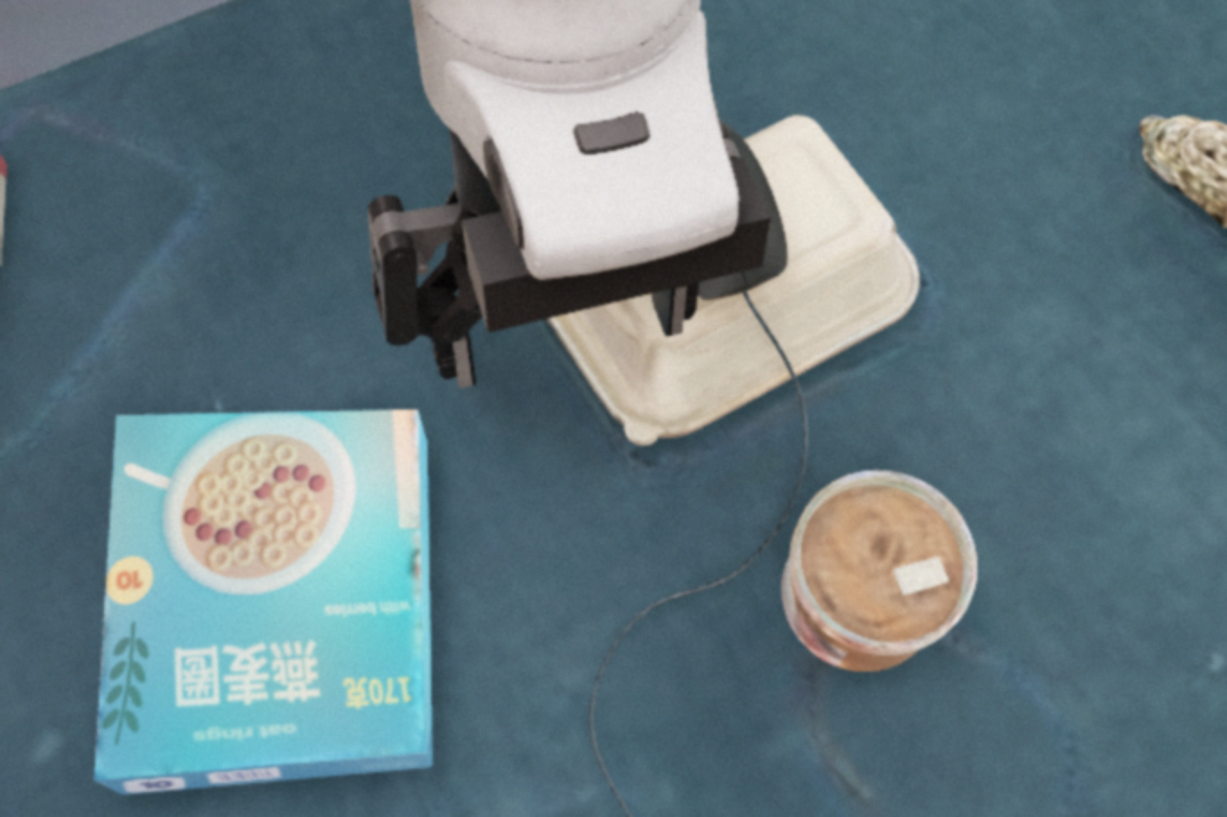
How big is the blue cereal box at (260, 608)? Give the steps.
Actual span ~ 16.8 cm
Edges: (257, 413), (263, 782)
Span in the image = sqrt((263 - 257)**2 + (782 - 413)**2) = 369 px
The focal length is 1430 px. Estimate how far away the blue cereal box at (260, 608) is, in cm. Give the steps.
Distance = focal length * actual span / span in the image = 1430 * 16.8 / 369 = 65.1 cm
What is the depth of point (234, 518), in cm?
64.9
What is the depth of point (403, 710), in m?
0.621
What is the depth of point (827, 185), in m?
0.726
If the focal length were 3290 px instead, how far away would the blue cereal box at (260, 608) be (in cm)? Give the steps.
Distance = focal length * actual span / span in the image = 3290 * 16.8 / 369 = 149.8 cm
